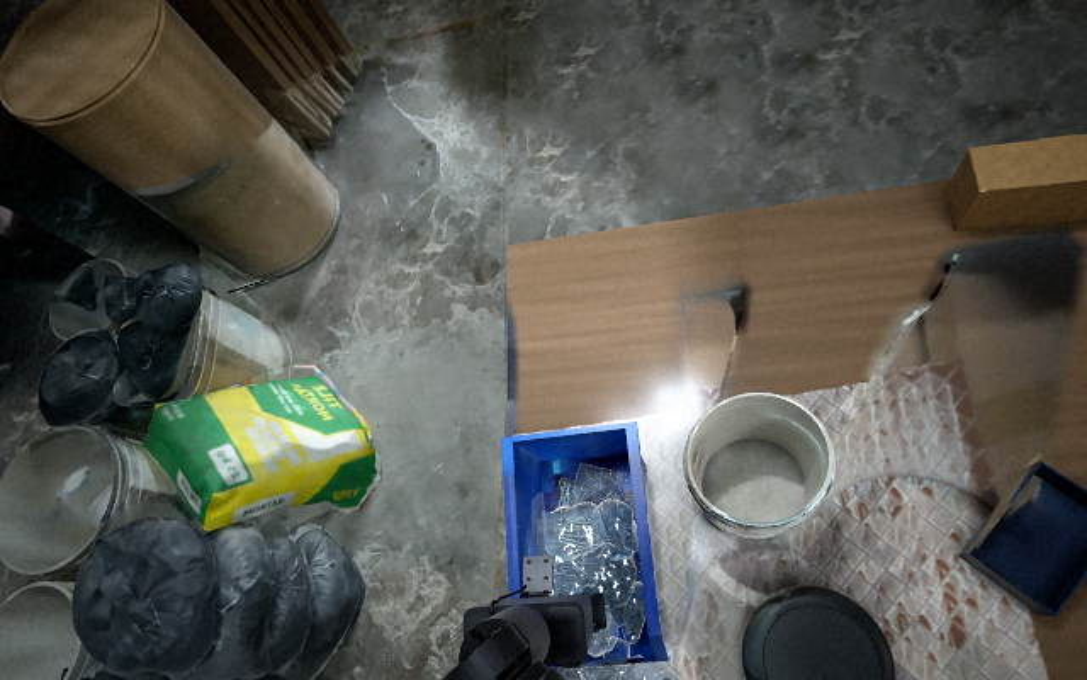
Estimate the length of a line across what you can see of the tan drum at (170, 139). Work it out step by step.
True size ≈ 45.2 cm
Opposite edges: (132, 196), (224, 63)
Apparent size = sqrt((224 - 132)^2 + (196 - 63)^2) = 162 px
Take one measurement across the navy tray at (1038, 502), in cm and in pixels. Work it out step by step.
True size ≈ 13.6 cm
Opposite edges: (1004, 589), (1080, 486)
Apparent size = sqrt((1080 - 1004)^2 + (589 - 486)^2) = 128 px
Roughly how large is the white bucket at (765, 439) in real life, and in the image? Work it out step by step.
True size ≈ 13.7 cm
Opposite edges: (706, 412), (809, 515)
Apparent size = sqrt((809 - 706)^2 + (515 - 412)^2) = 146 px
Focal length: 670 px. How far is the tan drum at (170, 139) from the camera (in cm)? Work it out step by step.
Distance = focal length * true size / apparent size = 670 * 45.2 / 162 = 186.9 cm
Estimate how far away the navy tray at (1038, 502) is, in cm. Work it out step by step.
Distance = focal length * true size / apparent size = 670 * 13.6 / 128 = 71.2 cm
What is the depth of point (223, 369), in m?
1.881
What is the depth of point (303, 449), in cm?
180.7
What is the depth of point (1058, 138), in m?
0.787
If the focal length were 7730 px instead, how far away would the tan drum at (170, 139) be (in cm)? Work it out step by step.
Distance = focal length * true size / apparent size = 7730 * 45.2 / 162 = 2156.8 cm
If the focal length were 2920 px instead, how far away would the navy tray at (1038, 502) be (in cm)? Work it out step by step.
Distance = focal length * true size / apparent size = 2920 * 13.6 / 128 = 310.2 cm
